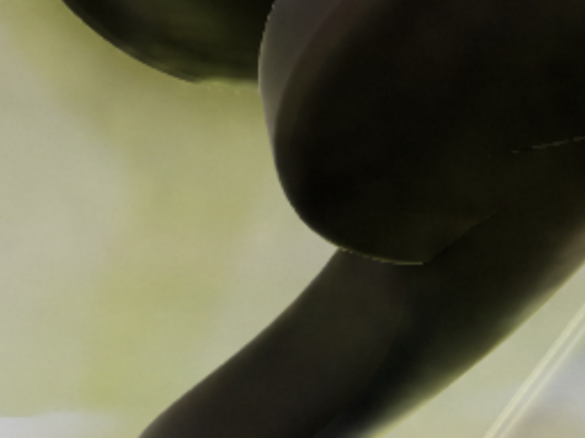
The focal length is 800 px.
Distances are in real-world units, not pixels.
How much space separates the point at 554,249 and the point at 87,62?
6.4 centimetres

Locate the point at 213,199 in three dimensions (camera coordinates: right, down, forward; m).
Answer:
(-0.012, -0.003, 0.118)

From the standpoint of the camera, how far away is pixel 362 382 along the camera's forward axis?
0.06 meters

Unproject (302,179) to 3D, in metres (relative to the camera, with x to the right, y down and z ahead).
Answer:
(0.000, -0.002, 0.047)

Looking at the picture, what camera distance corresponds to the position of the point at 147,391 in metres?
0.15

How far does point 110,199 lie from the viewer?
114 mm

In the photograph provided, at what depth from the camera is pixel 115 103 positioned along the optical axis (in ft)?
0.34

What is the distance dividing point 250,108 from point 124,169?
0.065ft

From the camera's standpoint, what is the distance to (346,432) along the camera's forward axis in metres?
0.07

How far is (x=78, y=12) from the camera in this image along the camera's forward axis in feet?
0.29

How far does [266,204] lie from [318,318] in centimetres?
5.6

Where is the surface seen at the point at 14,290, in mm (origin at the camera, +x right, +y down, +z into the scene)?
(-45, 12, 125)

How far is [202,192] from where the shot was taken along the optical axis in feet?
0.38

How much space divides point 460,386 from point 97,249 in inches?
3.32

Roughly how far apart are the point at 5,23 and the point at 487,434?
141 mm

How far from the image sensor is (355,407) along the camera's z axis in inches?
2.49

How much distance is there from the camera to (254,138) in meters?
0.11
